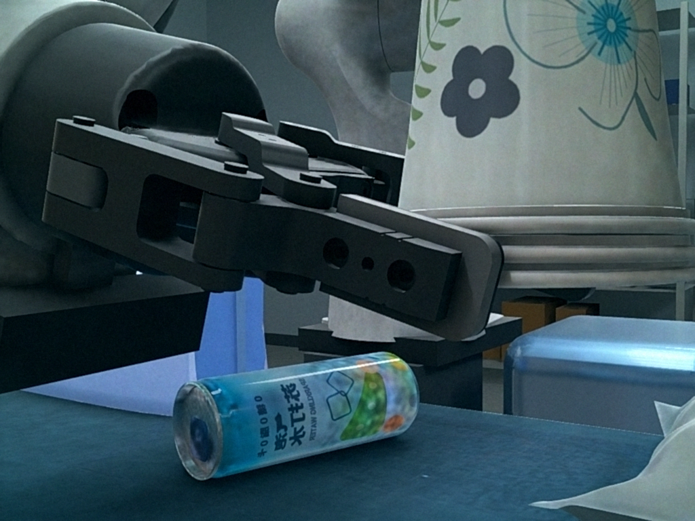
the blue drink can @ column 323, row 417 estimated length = 151 mm
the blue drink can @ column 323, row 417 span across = 53 mm
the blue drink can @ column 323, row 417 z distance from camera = 464 mm
